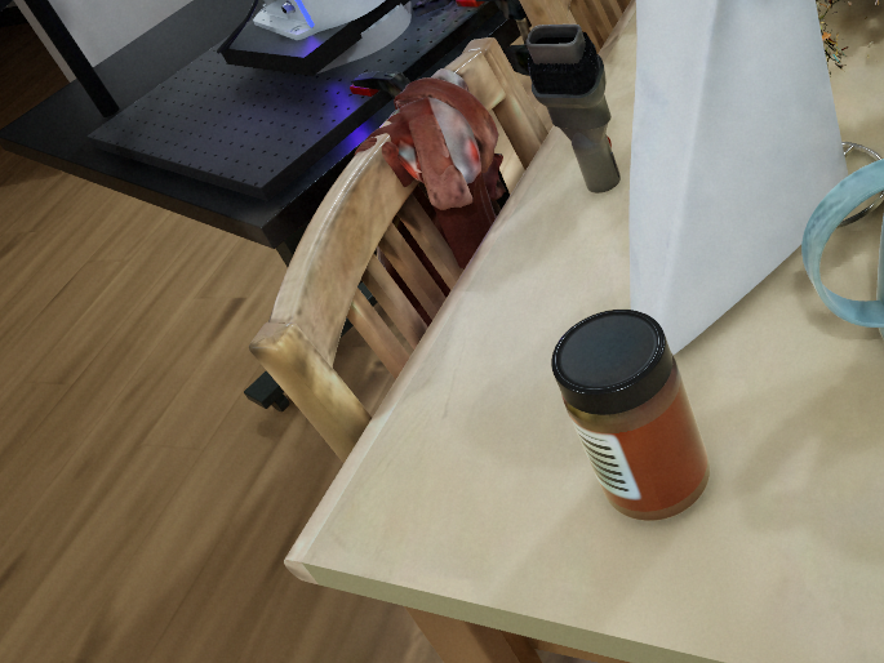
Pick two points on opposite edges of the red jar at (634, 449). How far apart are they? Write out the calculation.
Physical span: about 7.3 cm
Endpoints: (591, 466), (698, 424)
Apparent span = sqrt((698 - 591)^2 + (466 - 424)^2) = 115 px
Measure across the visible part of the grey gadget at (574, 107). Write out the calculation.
Physical span: about 5.7 cm
Endpoints: (548, 112), (607, 103)
Apparent span = sqrt((607 - 548)^2 + (112 - 103)^2) = 60 px
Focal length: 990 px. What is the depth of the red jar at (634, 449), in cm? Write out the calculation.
Depth = focal length * physical span / apparent span = 990 * 7.3 / 115 = 62.8 cm
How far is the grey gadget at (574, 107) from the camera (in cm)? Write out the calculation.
Depth = focal length * physical span / apparent span = 990 * 5.7 / 60 = 94.0 cm
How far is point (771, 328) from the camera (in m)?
0.743
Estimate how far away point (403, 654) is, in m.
1.505
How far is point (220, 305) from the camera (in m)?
2.448
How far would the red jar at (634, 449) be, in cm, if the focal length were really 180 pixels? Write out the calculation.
Depth = focal length * physical span / apparent span = 180 * 7.3 / 115 = 11.4 cm
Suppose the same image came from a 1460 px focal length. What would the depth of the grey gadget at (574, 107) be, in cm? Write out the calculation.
Depth = focal length * physical span / apparent span = 1460 * 5.7 / 60 = 138.7 cm
